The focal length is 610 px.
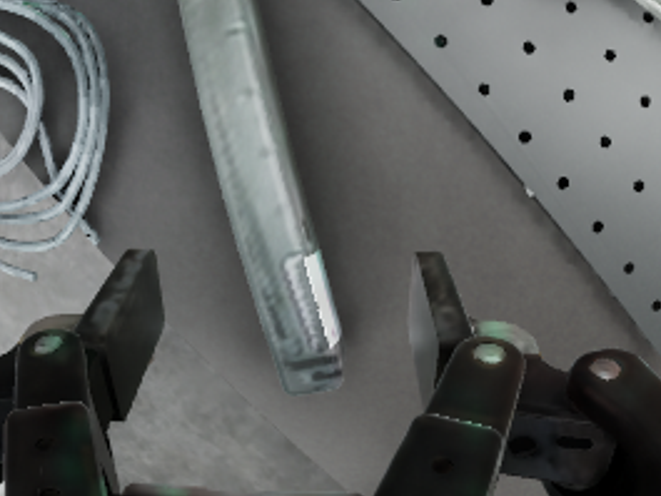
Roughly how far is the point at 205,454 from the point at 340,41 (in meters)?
1.06

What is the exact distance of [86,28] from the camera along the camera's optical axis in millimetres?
217

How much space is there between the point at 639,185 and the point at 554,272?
5.4cm

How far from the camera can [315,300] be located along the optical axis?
0.22 meters

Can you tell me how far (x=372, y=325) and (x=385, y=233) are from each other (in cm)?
4.2

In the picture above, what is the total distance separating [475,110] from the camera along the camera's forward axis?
22.8 cm

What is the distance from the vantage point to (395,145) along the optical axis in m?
0.24

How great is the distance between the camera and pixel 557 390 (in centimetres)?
9.2

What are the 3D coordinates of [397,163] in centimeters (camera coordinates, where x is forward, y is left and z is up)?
(24.6, -2.8, 3.5)

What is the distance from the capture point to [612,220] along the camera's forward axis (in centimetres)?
23.7

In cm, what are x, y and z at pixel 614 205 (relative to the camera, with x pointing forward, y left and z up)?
(23.5, -12.0, 1.6)

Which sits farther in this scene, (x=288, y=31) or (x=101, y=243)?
(x=101, y=243)

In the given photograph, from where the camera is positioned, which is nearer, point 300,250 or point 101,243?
point 300,250

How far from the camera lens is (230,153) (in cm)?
20.6

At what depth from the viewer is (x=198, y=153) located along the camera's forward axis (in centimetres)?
24.7

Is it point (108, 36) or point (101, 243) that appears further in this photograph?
point (101, 243)

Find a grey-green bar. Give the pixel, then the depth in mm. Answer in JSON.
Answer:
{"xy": [245, 78], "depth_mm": 200}

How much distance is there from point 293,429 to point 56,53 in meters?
0.20
